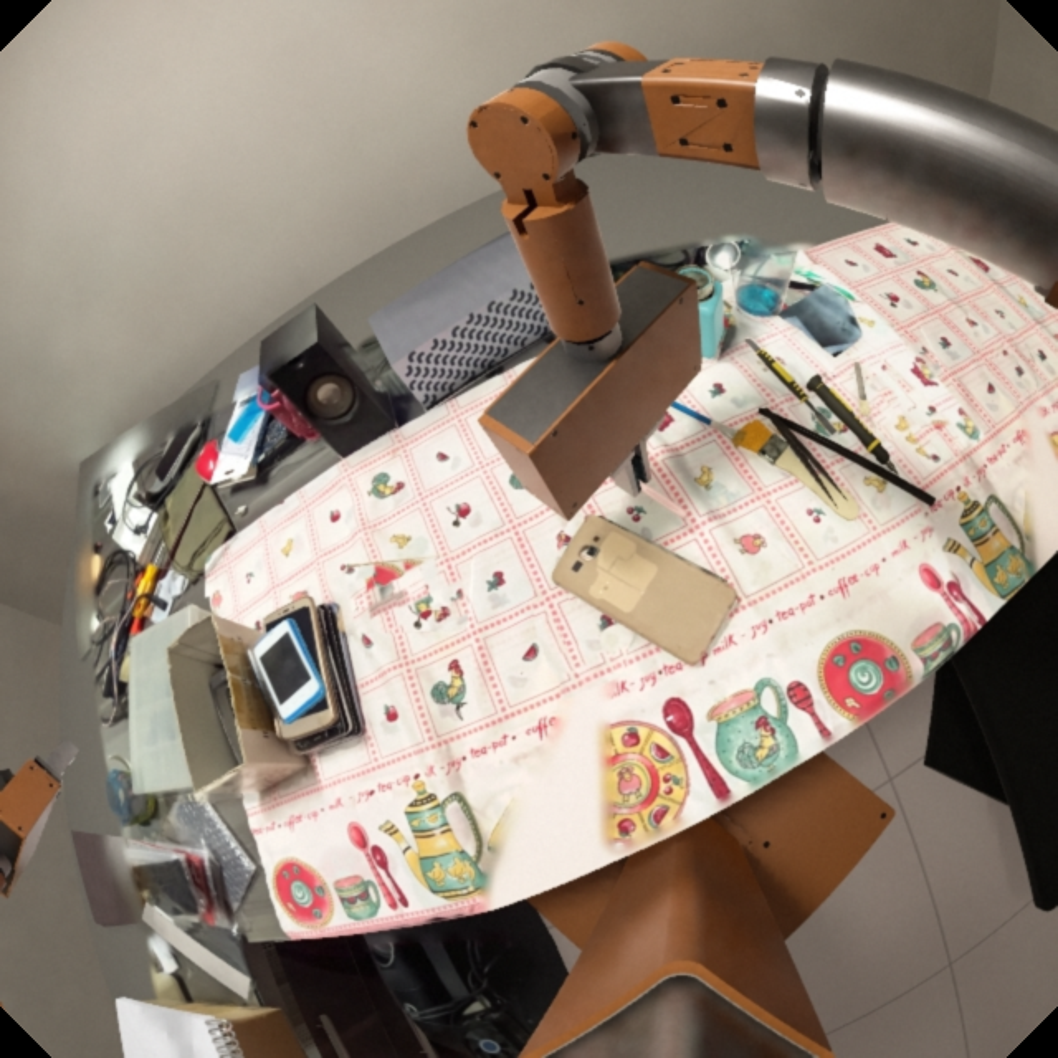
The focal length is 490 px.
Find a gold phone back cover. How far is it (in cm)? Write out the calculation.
Position in the image: (620, 571)
Opposite edges: (620, 624), (665, 550)
Apparent size = √((665 - 620)² + (624 - 550)²) = 87 px
Physical size ≈ 7.6 cm
Depth = focal length × physical size / apparent size = 490 × 7.6 / 87 = 42.8 cm
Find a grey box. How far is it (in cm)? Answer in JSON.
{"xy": [500, 301], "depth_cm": 51.2}
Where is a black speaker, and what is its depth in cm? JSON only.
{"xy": [313, 359], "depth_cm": 46.6}
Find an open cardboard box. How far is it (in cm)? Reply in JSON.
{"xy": [209, 658], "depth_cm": 50.9}
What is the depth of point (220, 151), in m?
0.610
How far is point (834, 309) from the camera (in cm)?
46.7
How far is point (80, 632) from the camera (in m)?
0.694
